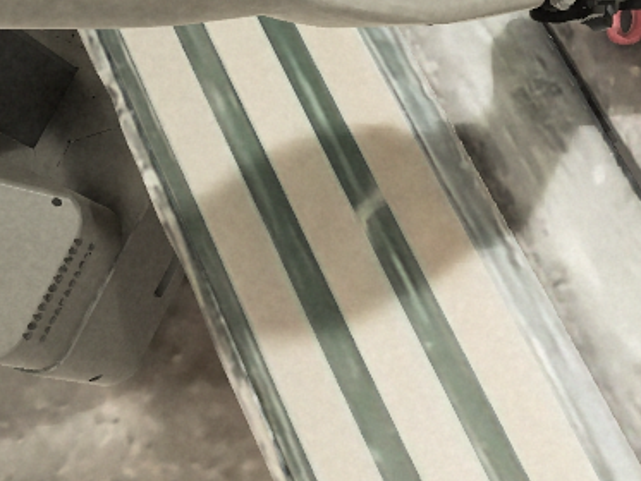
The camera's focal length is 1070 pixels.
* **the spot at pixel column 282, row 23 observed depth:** 33.0 inches
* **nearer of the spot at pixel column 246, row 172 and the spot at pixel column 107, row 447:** the spot at pixel column 246, row 172
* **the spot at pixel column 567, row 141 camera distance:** 30.5 inches
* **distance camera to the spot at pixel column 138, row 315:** 58.6 inches
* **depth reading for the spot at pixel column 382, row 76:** 31.8 inches
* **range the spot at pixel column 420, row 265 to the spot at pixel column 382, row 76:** 5.9 inches
